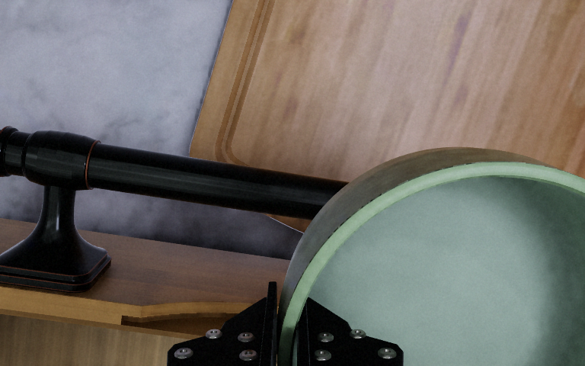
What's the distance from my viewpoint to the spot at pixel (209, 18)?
about 34.3 cm
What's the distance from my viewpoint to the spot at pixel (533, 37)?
about 33.9 cm
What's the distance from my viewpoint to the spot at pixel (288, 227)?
about 36.7 cm
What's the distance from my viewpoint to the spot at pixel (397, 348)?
about 14.6 cm
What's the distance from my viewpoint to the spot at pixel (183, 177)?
about 26.0 cm
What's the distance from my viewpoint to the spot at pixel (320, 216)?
about 17.1 cm
